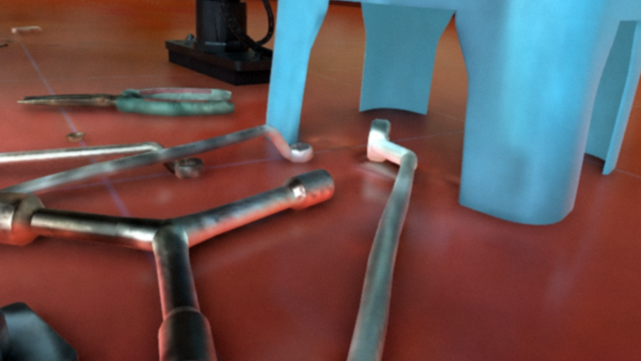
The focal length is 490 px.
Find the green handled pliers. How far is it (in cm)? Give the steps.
Position in the image: (135, 100)
Opposite edges: (18, 102), (231, 102)
Apparent span = 231 - 18 = 213 px
True span ≈ 16.7 cm
Distance from the camera = focal length · true span / apparent span = 490 · 16.7 / 213 = 38.4 cm
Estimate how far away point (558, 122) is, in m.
0.234
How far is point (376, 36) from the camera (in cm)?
44.7
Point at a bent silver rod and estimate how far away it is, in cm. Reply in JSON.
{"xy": [379, 257], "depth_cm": 16.9}
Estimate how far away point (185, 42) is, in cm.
66.0
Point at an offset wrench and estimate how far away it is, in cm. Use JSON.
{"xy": [171, 153], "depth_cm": 26.3}
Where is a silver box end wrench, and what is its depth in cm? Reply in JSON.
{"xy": [92, 150], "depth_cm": 26.5}
